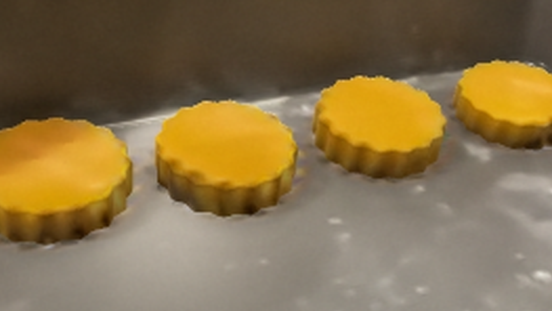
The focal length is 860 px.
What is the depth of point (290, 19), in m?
0.245
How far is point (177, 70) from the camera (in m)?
0.236
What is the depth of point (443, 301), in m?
0.194
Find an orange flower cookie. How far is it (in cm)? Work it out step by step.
Pixel: (242, 150)
Edge pixels: (155, 159), (298, 159)
Apparent size = 298 - 155 = 143 px
Actual size ≈ 3.5 cm
Distance from the camera = focal length · actual size / apparent size = 860 · 3.5 / 143 = 21.0 cm
